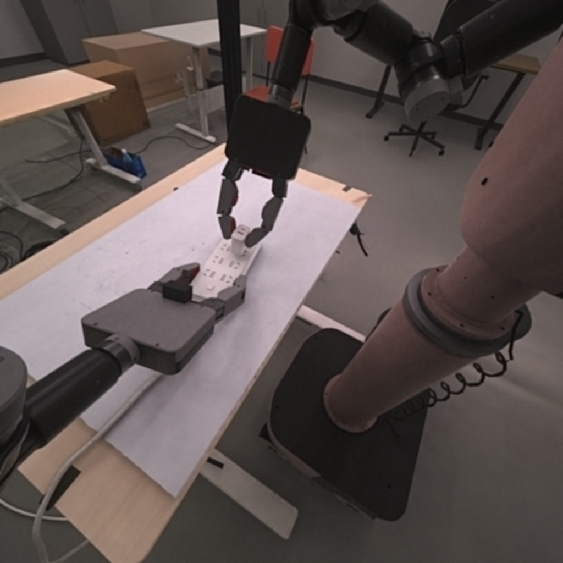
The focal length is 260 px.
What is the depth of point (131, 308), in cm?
37.7
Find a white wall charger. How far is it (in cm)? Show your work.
Position in the image: (240, 239)
Edges: (235, 254), (243, 224)
Size in the image = √((243 − 235)² + (254 − 224)²) = 31 px
Real size ≈ 6.8 cm
Depth = focal length × real size ÷ size in the image = 260 × 6.8 ÷ 31 = 57.0 cm
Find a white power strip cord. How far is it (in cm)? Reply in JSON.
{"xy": [50, 491], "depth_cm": 35.3}
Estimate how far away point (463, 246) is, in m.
1.883
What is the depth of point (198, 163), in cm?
91.9
